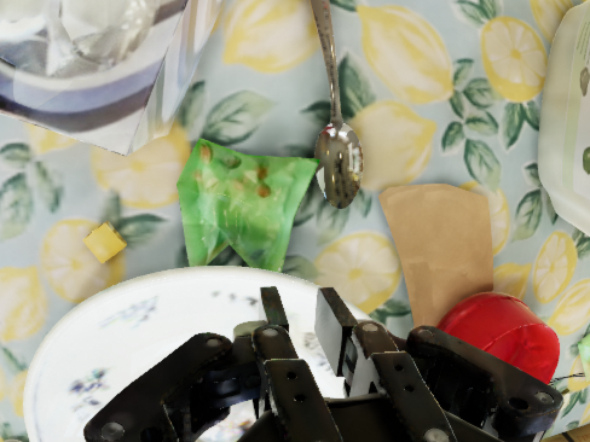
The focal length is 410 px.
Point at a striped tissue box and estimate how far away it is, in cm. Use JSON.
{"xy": [82, 33], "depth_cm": 13.4}
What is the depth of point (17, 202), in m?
0.30
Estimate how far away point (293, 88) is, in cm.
27.4
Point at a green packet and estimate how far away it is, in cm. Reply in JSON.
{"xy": [219, 178], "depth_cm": 28.6}
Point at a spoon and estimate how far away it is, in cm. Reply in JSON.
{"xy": [339, 152], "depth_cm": 29.0}
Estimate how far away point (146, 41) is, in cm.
14.8
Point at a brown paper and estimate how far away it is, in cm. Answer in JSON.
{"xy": [420, 227], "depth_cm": 30.9}
